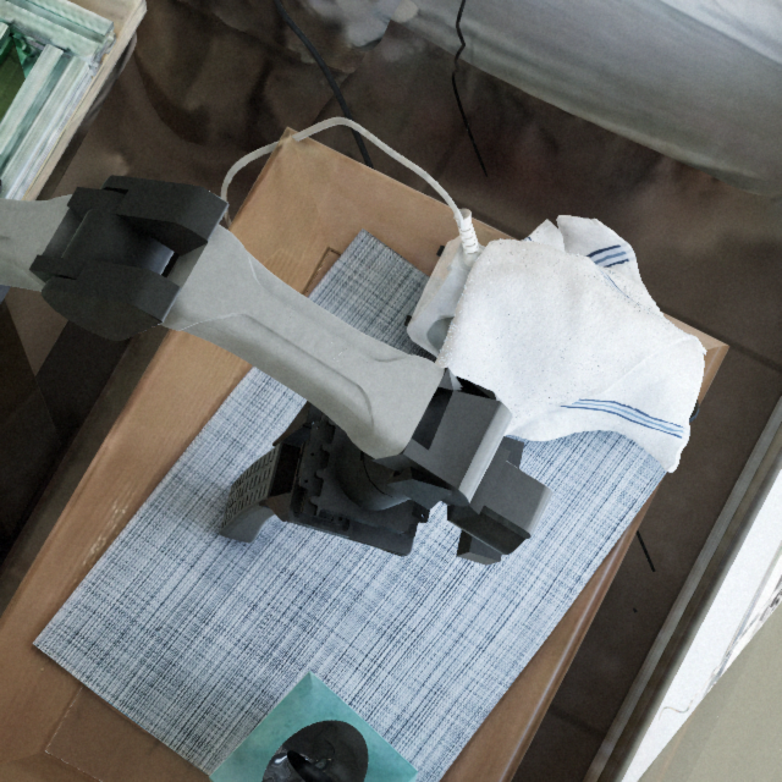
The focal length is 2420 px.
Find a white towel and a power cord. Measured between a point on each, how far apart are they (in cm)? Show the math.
White towel: pixel (551, 337), depth ≈ 190.8 cm
Power cord: pixel (445, 197), depth ≈ 189.2 cm
Offset across the image ≈ 13.8 cm
Depth offset = 190.8 - 189.2 = 1.6 cm
Straight-line distance = √(offset across the image² + depth offset²) = √(13.8² + 1.6²) = 13.9 cm
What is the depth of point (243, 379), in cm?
201.6
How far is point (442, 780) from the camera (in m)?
1.924
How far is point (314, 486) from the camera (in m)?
1.734
